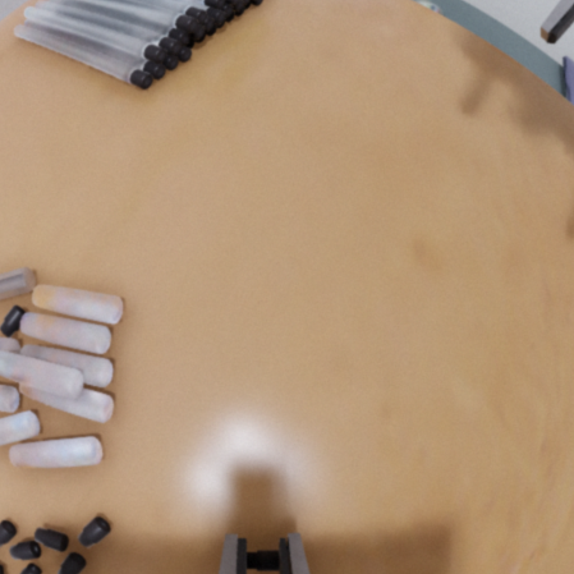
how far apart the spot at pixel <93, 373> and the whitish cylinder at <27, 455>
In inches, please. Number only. 1.7
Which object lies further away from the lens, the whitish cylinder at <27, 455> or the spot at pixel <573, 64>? spot at pixel <573, 64>
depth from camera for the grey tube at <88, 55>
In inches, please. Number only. 6.6
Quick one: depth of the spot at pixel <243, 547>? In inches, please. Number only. 4.0
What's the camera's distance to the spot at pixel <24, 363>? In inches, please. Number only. 4.3
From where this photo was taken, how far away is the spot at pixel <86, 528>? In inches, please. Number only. 4.1
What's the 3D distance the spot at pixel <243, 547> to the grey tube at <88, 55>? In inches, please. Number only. 9.8
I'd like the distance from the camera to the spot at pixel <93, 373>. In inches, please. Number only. 4.7
